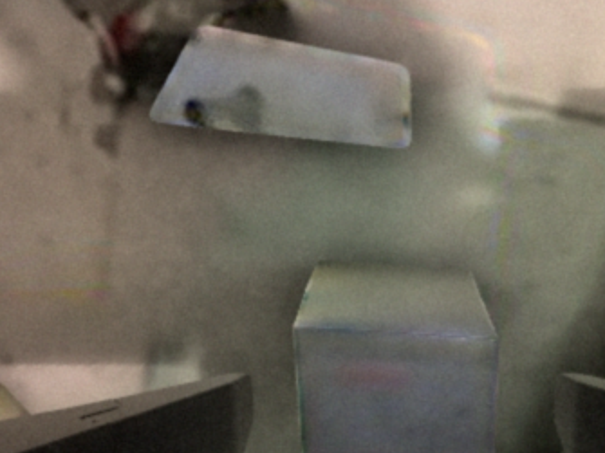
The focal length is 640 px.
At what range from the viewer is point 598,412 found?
10.0 cm

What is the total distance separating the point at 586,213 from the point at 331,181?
6.1 centimetres

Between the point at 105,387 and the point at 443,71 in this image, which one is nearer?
the point at 443,71

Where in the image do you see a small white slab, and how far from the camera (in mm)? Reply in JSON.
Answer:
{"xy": [239, 62], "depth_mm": 131}

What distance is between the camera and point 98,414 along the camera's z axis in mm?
87

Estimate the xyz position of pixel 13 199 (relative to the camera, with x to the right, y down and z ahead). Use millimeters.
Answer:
(-68, -6, 164)

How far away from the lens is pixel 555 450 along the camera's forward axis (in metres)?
0.161

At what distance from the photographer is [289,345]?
0.537 ft

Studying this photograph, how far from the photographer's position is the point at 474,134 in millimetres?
145

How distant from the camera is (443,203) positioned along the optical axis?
0.150 metres

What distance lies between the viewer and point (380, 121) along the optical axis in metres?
0.130

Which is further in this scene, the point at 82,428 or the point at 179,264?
the point at 179,264

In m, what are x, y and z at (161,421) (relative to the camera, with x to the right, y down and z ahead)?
(-0.019, 0.026, 0.091)

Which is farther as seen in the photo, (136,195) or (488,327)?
(136,195)

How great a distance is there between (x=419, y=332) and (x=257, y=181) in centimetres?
6.0

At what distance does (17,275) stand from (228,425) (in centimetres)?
8.1

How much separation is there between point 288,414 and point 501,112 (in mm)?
93

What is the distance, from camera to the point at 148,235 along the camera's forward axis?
162mm
